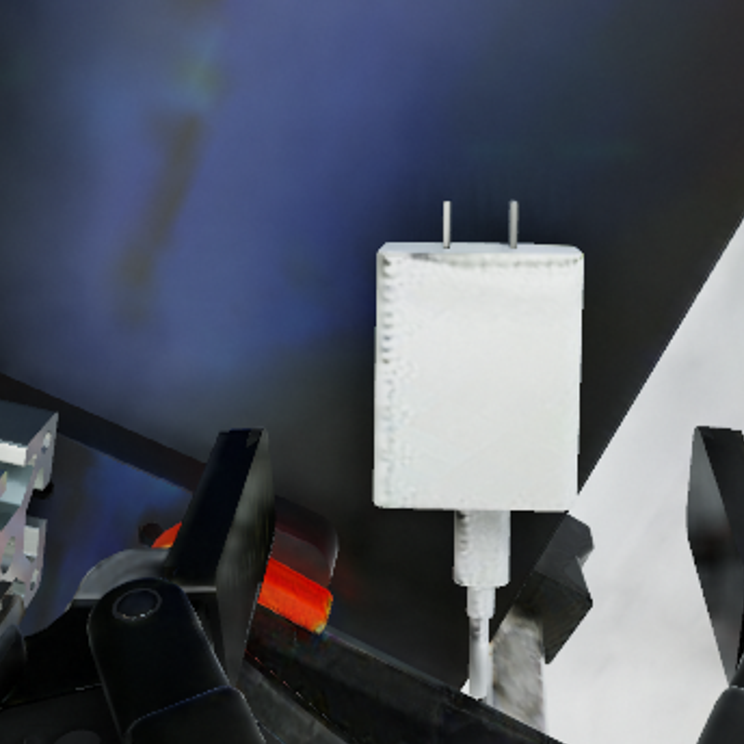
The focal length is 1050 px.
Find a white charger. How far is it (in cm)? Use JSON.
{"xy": [446, 342], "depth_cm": 18.9}
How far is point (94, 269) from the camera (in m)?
0.213
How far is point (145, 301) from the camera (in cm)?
21.5
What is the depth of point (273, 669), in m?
0.202
